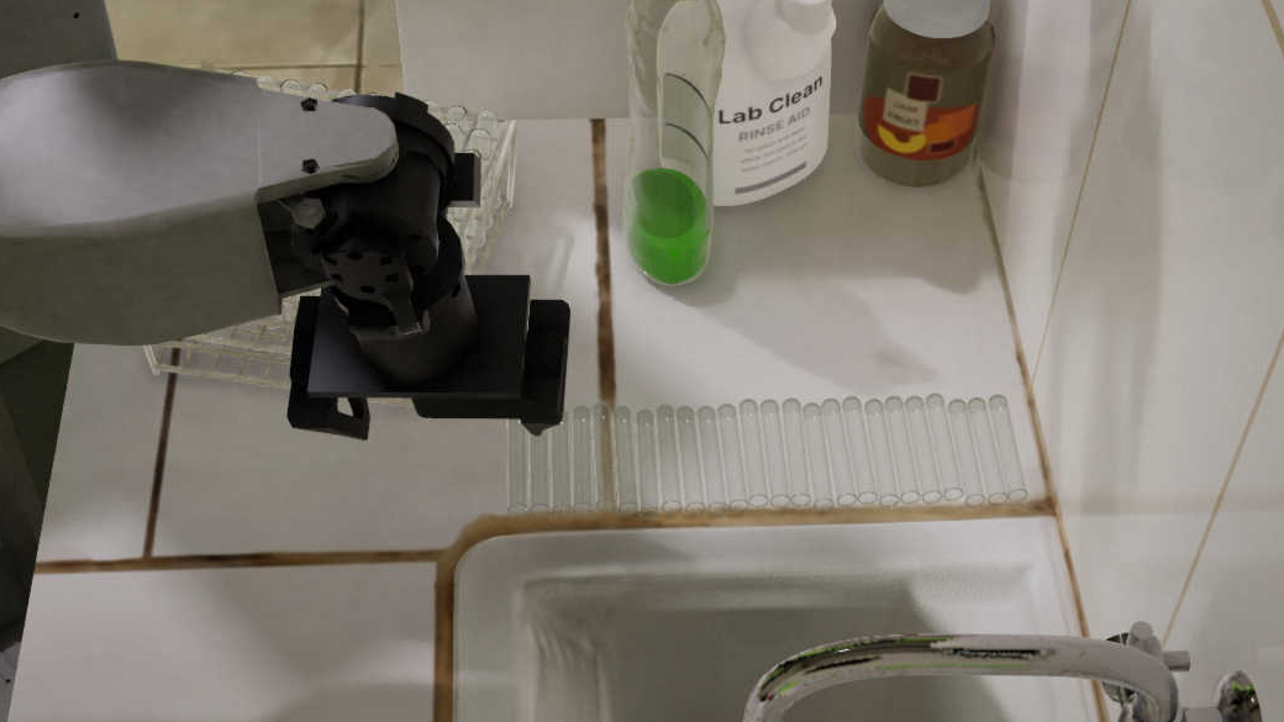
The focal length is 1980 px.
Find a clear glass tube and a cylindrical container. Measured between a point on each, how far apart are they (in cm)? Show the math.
Clear glass tube: pixel (514, 431), depth ≈ 110.1 cm
Cylindrical container: pixel (898, 93), depth ≈ 119.6 cm
Difference in the image plane ≈ 30.3 cm
Depth difference = 119.6 - 110.1 = 9.5 cm
Total distance = sqrt(difference in the image plane^2 + depth difference^2) = sqrt(30.3^2 + 9.5^2) = 31.8 cm
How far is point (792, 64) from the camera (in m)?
1.141
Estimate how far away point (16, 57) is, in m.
1.247
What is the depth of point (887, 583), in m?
1.063
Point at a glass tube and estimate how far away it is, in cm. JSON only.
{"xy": [684, 421], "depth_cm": 110.9}
